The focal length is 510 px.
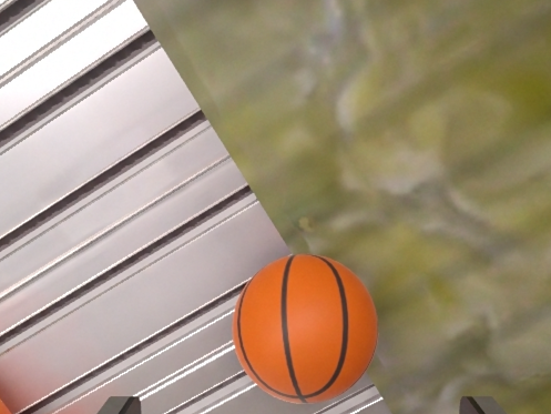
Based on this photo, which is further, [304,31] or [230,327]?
[230,327]

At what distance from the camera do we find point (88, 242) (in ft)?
0.812

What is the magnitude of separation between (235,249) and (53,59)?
0.116 metres

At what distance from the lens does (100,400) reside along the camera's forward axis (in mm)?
265

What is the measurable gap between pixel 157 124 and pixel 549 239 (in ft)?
0.617

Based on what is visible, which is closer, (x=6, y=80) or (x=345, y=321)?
(x=345, y=321)

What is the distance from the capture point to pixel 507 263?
23.9cm

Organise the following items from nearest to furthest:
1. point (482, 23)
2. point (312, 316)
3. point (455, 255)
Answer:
point (312, 316), point (482, 23), point (455, 255)

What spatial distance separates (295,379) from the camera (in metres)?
0.190

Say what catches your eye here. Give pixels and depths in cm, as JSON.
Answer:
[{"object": "small orange toy basketball", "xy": [312, 309], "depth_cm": 18.9}]

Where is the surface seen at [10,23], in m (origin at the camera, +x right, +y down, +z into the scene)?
(-0.117, -0.081, 0.231)

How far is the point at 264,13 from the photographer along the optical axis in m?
0.219

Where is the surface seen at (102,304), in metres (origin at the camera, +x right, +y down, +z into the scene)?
(-0.085, 0.048, 0.253)

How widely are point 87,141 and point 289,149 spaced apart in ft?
0.302

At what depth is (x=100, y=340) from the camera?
10.14 inches

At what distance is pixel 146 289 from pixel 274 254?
0.213ft

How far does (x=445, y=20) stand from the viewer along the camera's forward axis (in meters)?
0.216

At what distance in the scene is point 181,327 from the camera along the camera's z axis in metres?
0.262
